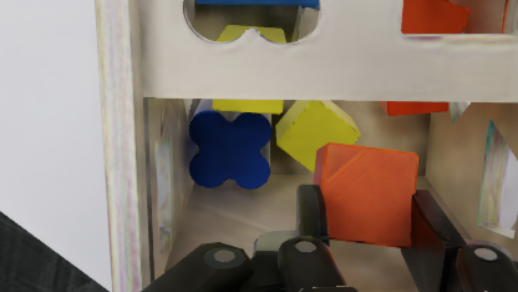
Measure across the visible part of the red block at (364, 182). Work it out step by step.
Real size ≈ 2.8 cm
Edge pixels: (358, 243), (369, 147)
Apparent size = √((369 - 358)² + (243 - 147)²) = 97 px
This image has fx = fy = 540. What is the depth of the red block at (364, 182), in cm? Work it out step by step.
Depth = focal length · real size / apparent size = 540 · 2.8 / 97 = 15.6 cm
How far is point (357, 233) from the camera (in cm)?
15.9
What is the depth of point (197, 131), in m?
0.237
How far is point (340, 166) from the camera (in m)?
0.161
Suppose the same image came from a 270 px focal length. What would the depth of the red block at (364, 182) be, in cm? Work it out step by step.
Depth = focal length · real size / apparent size = 270 · 2.8 / 97 = 7.8 cm
